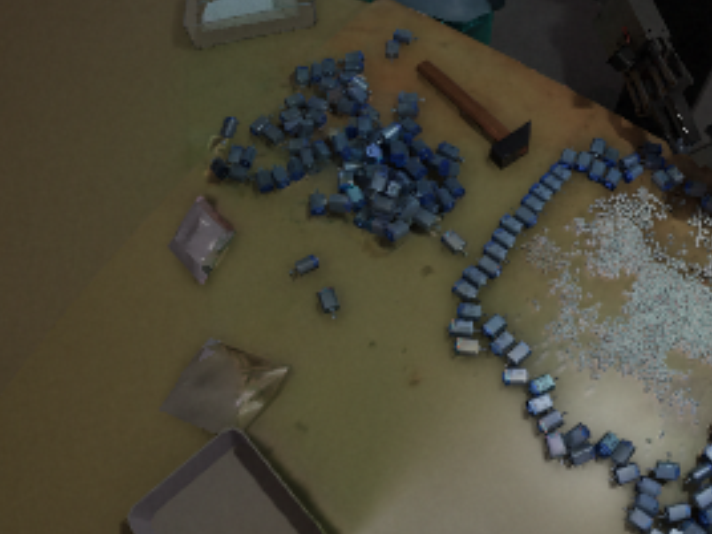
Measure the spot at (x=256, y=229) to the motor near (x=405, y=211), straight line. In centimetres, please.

Roughly 18.8 cm in a straight line.

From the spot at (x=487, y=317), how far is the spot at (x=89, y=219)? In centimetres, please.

It comes to 54.6 cm.

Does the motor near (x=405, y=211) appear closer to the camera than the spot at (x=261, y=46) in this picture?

Yes

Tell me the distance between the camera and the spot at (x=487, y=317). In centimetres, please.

72.4 cm.

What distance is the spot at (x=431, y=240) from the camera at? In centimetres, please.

77.4 cm, roughly.

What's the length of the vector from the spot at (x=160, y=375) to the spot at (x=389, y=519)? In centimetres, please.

~30.3 cm

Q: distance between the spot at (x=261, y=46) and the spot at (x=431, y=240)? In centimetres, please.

approx 42.9 cm

